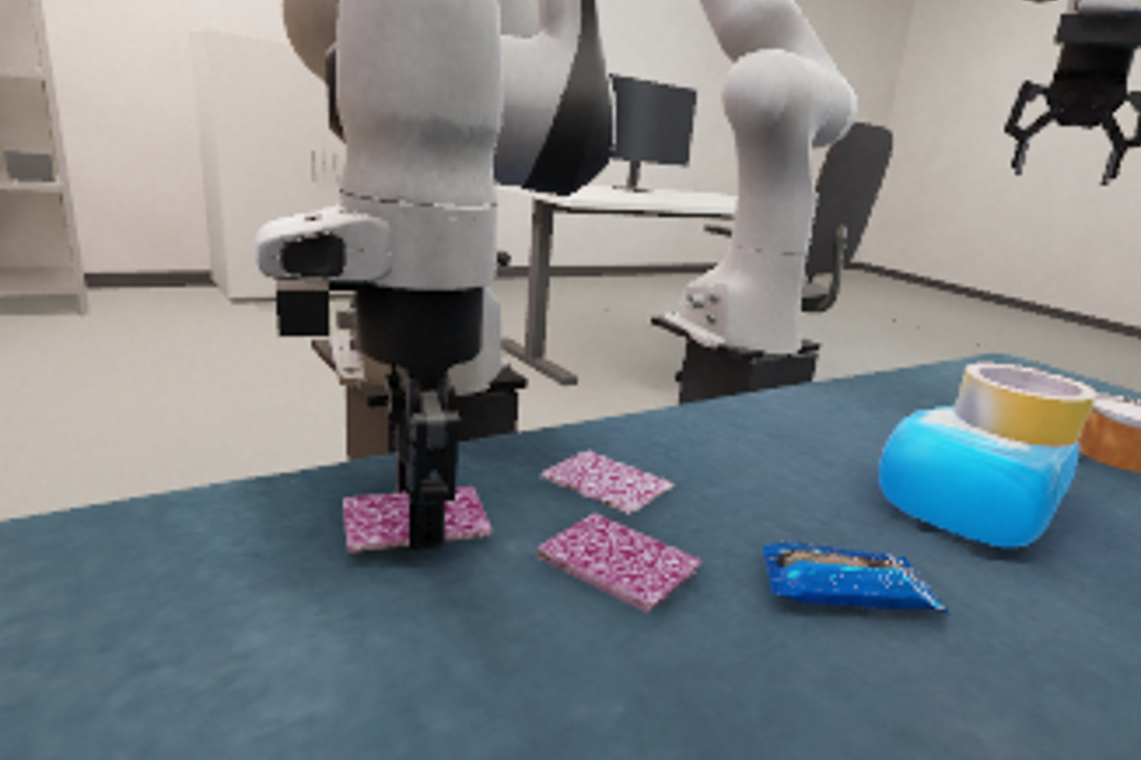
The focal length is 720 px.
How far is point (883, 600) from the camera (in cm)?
45.4
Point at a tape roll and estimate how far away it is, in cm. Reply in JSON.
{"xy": [1048, 425], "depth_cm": 56.8}
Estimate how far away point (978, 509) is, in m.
0.546
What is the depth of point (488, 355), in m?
0.761
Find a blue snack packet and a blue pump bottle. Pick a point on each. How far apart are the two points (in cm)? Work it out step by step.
Blue snack packet: at (799, 579), depth ≈ 45.7 cm
Blue pump bottle: at (1002, 481), depth ≈ 53.4 cm
Offset in the image plane ≈ 17.5 cm
Depth offset = 53.4 − 45.7 = 7.7 cm
Straight-line distance = √(offset in the image plane² + depth offset²) = √(17.5² + 7.7²) = 19.1 cm
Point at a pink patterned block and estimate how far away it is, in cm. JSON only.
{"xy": [635, 492], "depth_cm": 57.2}
